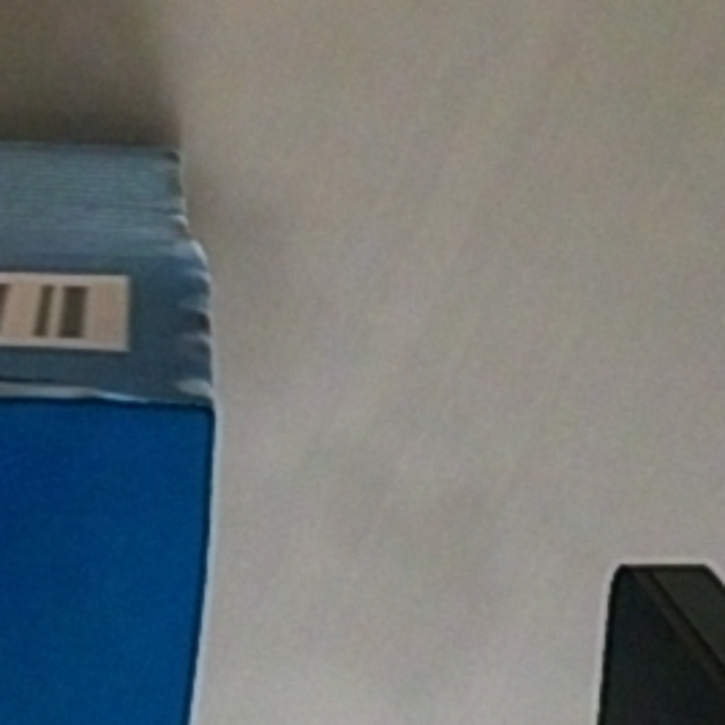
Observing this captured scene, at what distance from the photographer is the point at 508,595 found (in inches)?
12.71

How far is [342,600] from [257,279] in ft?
0.198

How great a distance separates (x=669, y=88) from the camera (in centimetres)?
30.4

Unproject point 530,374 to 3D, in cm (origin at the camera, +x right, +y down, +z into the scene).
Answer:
(2.9, 0.2, 31.3)

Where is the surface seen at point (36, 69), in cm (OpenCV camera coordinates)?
(-5.2, -4.7, 28.6)

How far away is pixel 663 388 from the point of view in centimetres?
31.7

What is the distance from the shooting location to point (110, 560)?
0.164 m

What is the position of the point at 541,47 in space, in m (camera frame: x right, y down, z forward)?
(0.029, -0.051, 0.298)

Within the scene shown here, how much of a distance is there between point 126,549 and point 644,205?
16.6 centimetres

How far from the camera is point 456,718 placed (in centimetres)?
32.8

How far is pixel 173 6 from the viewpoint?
287mm

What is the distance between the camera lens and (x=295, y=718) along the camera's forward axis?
0.323 meters

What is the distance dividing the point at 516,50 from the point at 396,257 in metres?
0.039

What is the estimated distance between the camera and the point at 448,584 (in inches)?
12.62

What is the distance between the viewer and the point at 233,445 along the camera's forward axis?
30.7 centimetres

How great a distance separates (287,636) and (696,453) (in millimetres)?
79

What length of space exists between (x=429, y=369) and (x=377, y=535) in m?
0.031
